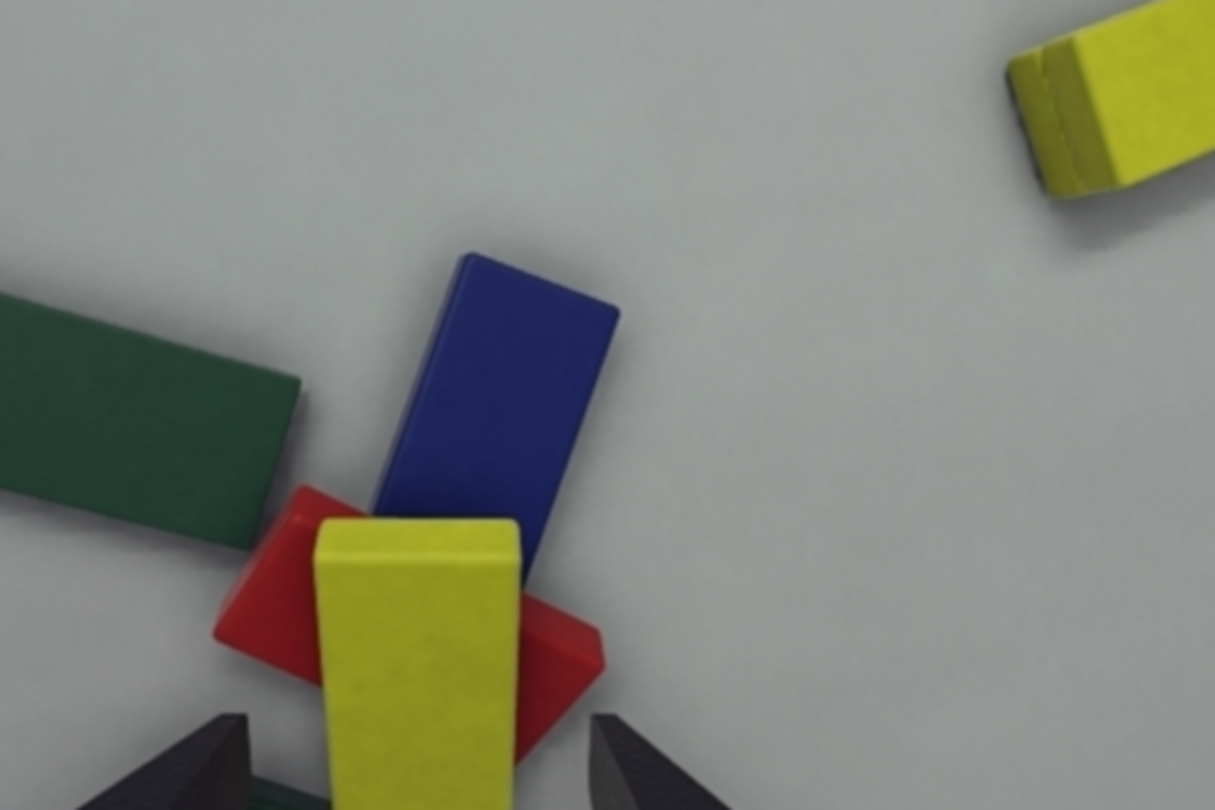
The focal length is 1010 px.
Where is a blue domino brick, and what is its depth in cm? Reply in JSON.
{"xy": [485, 410], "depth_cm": 12.4}
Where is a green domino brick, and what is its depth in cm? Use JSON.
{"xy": [42, 384], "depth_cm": 11.4}
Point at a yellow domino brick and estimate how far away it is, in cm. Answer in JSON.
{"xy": [456, 674], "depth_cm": 10.9}
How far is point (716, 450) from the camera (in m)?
0.14
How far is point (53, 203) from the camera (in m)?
0.12
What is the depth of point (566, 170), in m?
0.13
